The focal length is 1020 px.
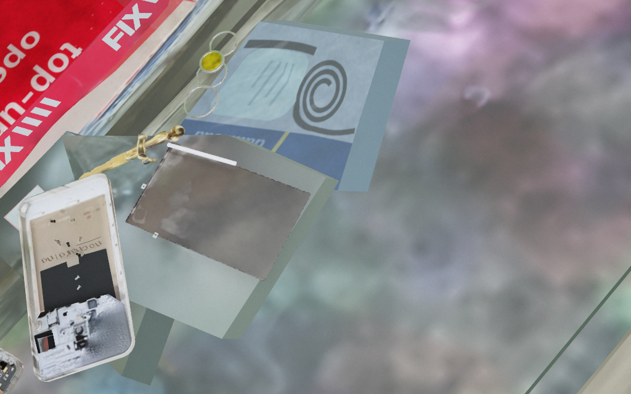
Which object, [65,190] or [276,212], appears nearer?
[276,212]

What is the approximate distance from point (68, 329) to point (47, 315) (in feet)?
0.07

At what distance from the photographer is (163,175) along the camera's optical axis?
790 millimetres

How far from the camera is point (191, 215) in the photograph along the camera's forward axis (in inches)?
30.23

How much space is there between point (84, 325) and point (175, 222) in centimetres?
10.1

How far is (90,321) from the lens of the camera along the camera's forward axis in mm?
747

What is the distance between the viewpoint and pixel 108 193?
795 millimetres

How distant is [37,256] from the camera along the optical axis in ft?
2.59

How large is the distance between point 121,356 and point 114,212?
117 millimetres

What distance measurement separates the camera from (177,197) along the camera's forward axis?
0.78 m

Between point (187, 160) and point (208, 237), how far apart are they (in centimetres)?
7.0

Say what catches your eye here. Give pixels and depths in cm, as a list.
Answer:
- phone back cover (82,202): 79.9 cm
- silver linked rings (210,62): 82.0 cm
- flat reflective panel (211,204): 76.7 cm

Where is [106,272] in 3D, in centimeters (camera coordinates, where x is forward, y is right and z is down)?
(76.7, -15.7, 5.7)

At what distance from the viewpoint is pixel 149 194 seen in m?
0.79

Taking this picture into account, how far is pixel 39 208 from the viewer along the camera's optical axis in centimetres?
80.8

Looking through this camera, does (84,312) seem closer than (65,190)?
Yes

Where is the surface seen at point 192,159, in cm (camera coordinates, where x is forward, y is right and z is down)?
(78.9, -9.5, -2.9)
